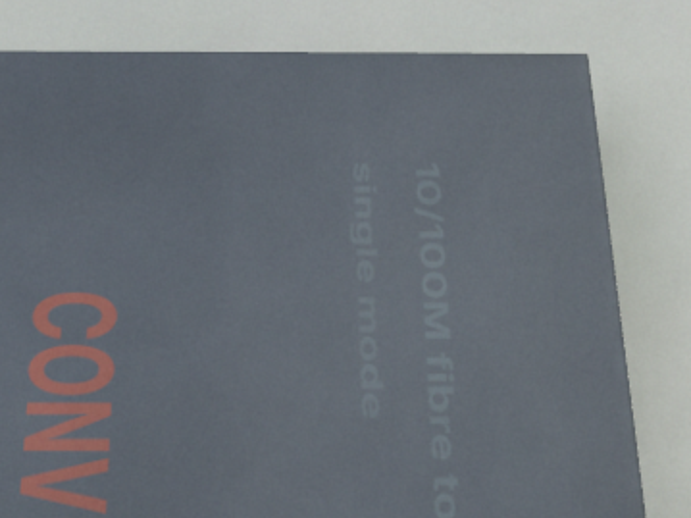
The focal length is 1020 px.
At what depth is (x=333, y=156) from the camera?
0.12m

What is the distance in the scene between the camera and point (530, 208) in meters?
0.12

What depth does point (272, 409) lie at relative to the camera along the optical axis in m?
0.10

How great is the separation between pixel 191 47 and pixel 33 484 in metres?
0.13

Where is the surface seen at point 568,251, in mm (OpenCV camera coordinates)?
(25, -1, 116)

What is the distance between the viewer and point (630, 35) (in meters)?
0.22

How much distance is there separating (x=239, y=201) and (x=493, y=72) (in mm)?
34

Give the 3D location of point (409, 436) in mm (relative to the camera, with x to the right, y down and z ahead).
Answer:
(7, 18, 105)

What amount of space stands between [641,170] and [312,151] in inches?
4.38

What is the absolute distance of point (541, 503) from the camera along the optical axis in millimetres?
104

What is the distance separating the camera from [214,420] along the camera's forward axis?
0.342 feet

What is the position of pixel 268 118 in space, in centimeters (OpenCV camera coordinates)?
(-0.9, -1.6, 11.9)

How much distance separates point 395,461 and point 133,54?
57 millimetres

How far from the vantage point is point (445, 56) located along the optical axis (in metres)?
0.12

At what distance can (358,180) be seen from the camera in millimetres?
117

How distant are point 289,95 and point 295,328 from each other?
29 mm

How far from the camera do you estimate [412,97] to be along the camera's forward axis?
122 millimetres
